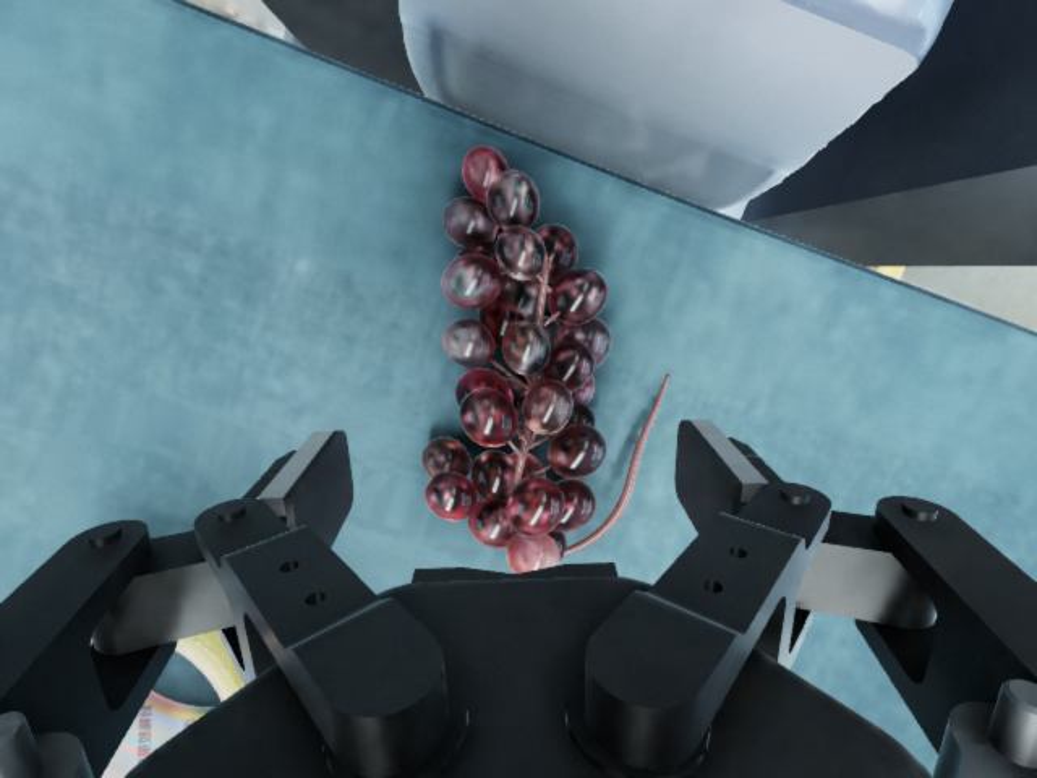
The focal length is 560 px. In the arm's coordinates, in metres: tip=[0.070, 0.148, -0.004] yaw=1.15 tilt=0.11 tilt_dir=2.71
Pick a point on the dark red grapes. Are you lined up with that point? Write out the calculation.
Dark red grapes: pixel (488, 266)
Going straight down, the gripper lands at: (512, 411)
Offset right in the image ≈ -0.006 m
Offset up in the image ≈ 0.049 m
Image right, in the arm's axes = (cos(yaw), sin(yaw)) = (cos(1.15), sin(1.15)) = (0.408, 0.913)
Image up, in the arm's axes = (-sin(yaw), cos(yaw)) = (-0.913, 0.408)
Move = offset right · image right + offset up · image up = -0.006 · (0.408, 0.913) + 0.049 · (-0.913, 0.408) = (-0.047, 0.015) m
Target = tip + move = (0.070, 0.148) + (-0.047, 0.015) = (0.023, 0.163) m
Distance to move = √((-0.047)² + 0.015²) = 0.049 m
Lined up (within 0.02 m)? 0.049 ≥ 0.02, so no
